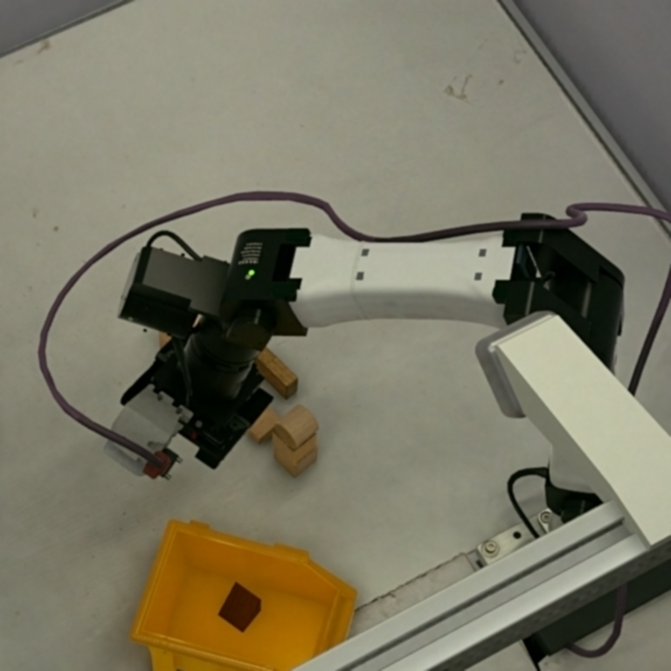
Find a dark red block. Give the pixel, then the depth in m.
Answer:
(233, 606), 2.035 m

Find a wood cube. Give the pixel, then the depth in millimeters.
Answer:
[291,468], 2101 millimeters

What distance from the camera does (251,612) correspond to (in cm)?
202.9

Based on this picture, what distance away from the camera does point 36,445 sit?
6.951 feet

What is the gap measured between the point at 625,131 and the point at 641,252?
163 mm

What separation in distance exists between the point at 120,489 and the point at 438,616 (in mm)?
1154

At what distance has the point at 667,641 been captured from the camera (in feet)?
6.740

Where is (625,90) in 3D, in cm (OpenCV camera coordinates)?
(29.9, -25.3, 230.0)

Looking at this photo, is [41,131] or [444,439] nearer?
[444,439]

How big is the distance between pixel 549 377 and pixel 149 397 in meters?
0.860

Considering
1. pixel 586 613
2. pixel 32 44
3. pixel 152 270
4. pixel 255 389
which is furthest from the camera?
pixel 32 44

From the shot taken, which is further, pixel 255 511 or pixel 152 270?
pixel 255 511

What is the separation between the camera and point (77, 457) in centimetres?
211.5

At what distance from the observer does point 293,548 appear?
6.559ft

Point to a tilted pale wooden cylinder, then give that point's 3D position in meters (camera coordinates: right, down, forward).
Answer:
[297,418], at (-0.035, 0.077, 2.043)

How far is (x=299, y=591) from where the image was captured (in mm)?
2042

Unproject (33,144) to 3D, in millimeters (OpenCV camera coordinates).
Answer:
(-308, -195, 2273)

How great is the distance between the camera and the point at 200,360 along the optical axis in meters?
1.853

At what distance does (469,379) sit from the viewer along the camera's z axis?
217.2 centimetres

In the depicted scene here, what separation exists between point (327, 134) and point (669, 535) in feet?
4.426
